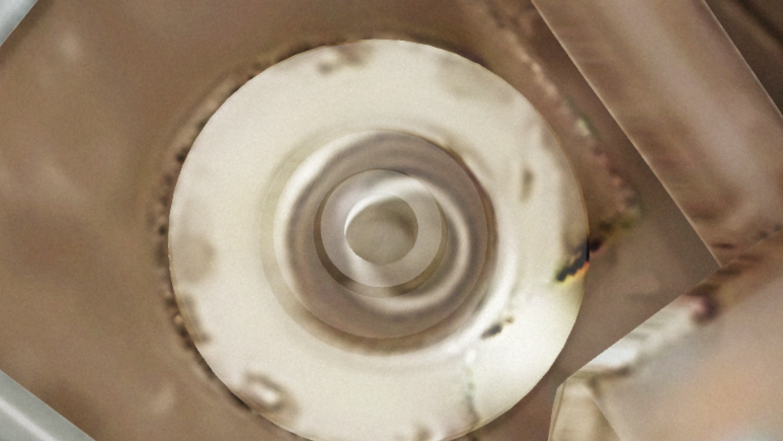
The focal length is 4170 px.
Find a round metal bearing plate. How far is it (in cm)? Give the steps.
Position in the image: (407, 225)
Endpoints: (168, 245), (589, 245)
Apparent span = 589 - 168 = 421 px
Physical span ≈ 6.3 cm
Depth = focal length × physical span / apparent span = 4170 × 6.3 / 421 = 62.4 cm
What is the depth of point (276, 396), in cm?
61.9
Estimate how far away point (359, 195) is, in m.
0.62
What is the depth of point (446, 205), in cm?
62.2
